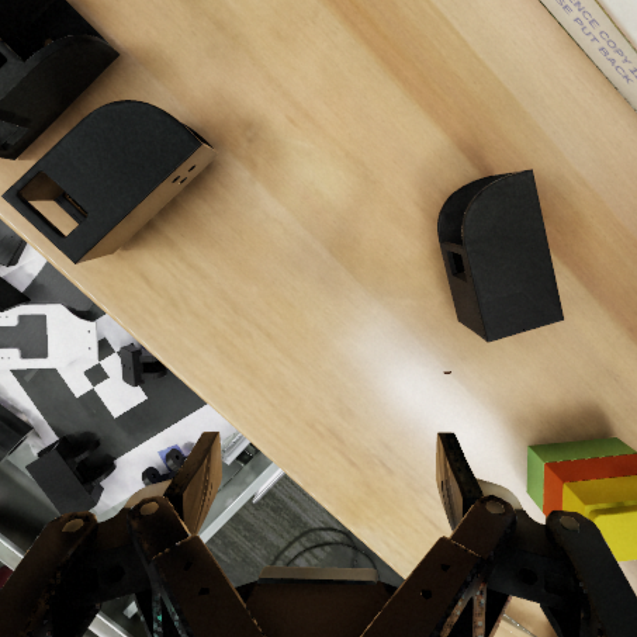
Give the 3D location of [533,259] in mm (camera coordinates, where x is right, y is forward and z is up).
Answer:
(113, 217, 32)

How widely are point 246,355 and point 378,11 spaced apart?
0.707ft

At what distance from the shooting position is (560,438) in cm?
29.6

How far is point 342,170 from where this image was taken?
0.803ft

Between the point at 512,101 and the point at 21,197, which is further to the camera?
the point at 512,101

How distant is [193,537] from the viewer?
0.12 meters

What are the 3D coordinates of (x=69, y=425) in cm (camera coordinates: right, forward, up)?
(-27.0, 53.1, -10.9)

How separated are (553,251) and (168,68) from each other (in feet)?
0.83

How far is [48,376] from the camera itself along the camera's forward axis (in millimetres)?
516

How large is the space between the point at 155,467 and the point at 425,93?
0.50m

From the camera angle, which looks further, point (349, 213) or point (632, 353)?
point (632, 353)

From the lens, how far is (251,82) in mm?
230

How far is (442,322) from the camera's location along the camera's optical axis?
272 millimetres

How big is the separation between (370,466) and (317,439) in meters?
0.04

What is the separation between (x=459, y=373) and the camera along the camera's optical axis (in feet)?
0.92

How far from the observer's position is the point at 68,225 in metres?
0.25

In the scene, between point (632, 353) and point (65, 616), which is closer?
point (65, 616)
